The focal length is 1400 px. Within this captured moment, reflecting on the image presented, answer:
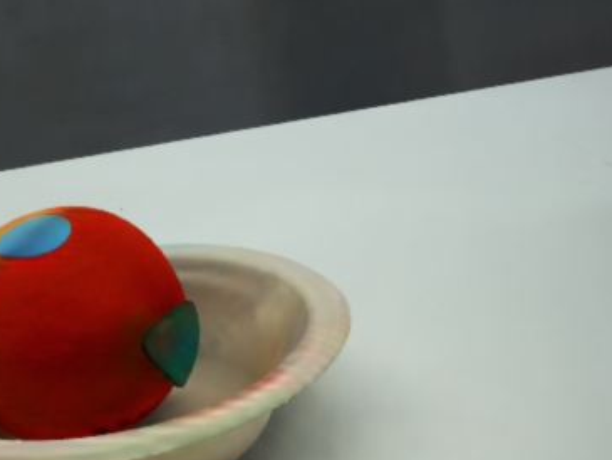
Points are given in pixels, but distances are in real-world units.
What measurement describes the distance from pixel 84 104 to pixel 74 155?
0.131 ft

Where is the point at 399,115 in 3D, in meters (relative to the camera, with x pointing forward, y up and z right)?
(0.775, 0.062, 0.051)

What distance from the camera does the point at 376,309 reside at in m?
0.543

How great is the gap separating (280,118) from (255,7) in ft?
0.286

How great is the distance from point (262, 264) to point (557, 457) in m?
0.124

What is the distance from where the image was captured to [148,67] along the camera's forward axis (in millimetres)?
1037

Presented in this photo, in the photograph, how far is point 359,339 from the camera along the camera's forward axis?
520 mm

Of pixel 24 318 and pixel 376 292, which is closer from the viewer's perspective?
pixel 24 318

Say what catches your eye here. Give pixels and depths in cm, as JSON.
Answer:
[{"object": "red round toy", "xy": [42, 360], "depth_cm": 42.2}]

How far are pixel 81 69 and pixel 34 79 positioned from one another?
0.116 feet

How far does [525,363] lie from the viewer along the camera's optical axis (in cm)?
48.8

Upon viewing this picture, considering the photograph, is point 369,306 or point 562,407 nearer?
point 562,407

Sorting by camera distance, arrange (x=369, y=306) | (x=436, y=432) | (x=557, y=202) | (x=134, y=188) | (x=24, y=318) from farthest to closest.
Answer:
(x=134, y=188) → (x=557, y=202) → (x=369, y=306) → (x=436, y=432) → (x=24, y=318)

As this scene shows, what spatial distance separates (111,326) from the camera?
427 mm

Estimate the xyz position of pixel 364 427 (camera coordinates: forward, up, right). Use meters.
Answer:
(0.459, -0.064, 0.019)

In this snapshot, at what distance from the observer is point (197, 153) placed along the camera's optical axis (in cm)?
75.5

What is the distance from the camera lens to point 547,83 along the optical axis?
2.611 ft

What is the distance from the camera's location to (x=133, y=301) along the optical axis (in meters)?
0.433
